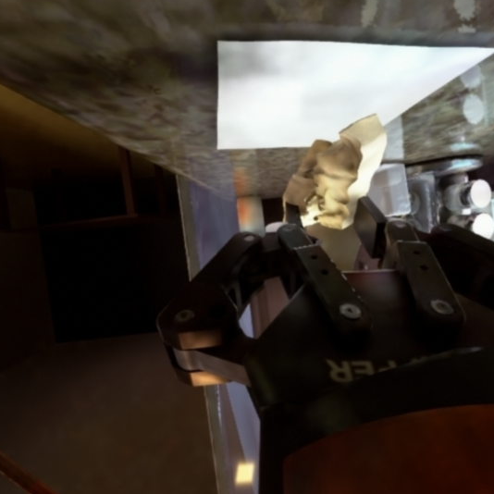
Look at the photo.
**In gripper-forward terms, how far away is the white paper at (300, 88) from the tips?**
3 centimeters.

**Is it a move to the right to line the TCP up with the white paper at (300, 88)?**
No.

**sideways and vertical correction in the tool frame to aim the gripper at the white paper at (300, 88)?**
Left: 2 centimeters; up: 7 centimeters.

